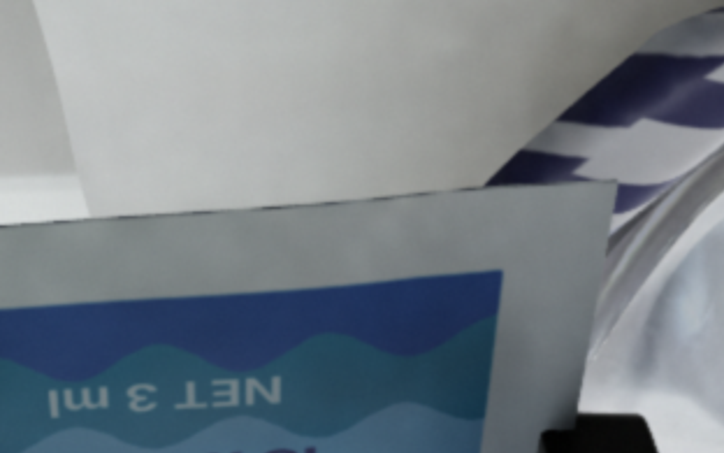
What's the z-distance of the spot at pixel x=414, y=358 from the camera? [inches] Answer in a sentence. From the lens, the spot at pixel x=414, y=358 is about 2.7 in away.
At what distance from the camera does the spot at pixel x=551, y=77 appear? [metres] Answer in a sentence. The camera is separated from the spot at pixel x=551, y=77 by 0.157 m.
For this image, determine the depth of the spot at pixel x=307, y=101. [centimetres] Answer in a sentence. From where the picture was taken, the spot at pixel x=307, y=101 is about 15.7 cm away.
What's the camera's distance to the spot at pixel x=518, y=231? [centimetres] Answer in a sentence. From the viewpoint of this photo, the spot at pixel x=518, y=231 is 6.5 cm away.
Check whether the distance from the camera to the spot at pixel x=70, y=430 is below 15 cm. yes
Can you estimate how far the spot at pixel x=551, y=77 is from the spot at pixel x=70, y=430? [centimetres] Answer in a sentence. The actual distance between the spot at pixel x=70, y=430 and the spot at pixel x=551, y=77 is close to 10.2 cm.
